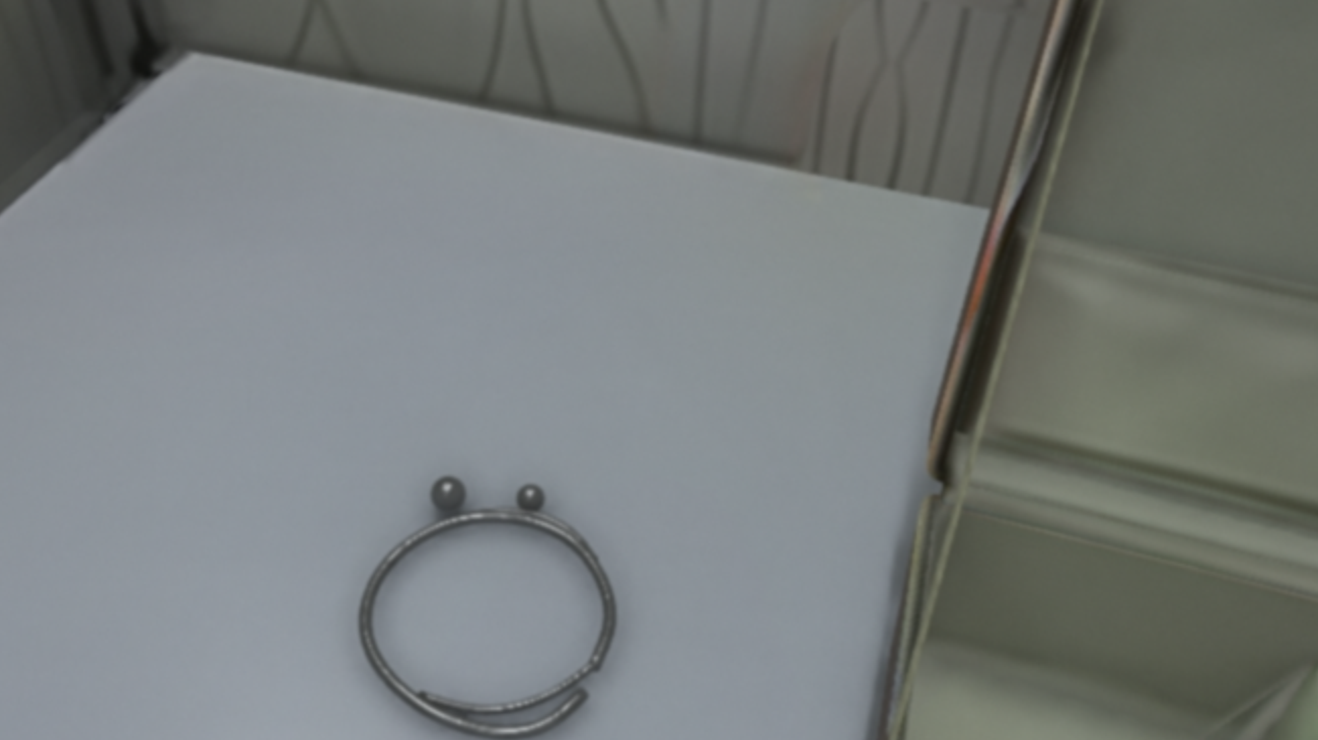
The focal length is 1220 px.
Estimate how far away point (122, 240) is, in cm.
45.1
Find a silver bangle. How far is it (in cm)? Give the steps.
Location: (420, 702)
Edge pixels: (397, 695), (591, 549)
Size in pixels = sqrt((591 - 397)**2 + (695 - 549)**2) = 243 px
True size ~ 6.6 cm
Distance = focal length * true size / size in pixels = 1220 * 6.6 / 243 = 33.1 cm
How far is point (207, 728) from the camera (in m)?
0.303
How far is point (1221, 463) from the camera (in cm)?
27.8
